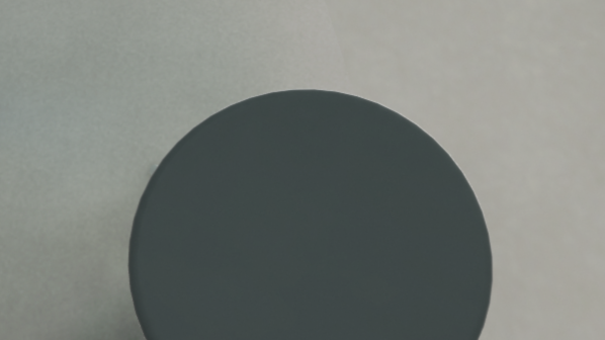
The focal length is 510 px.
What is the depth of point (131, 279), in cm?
40.5
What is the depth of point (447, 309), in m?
0.401
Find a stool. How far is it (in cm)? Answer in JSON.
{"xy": [350, 325], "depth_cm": 39.6}
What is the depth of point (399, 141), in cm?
43.8
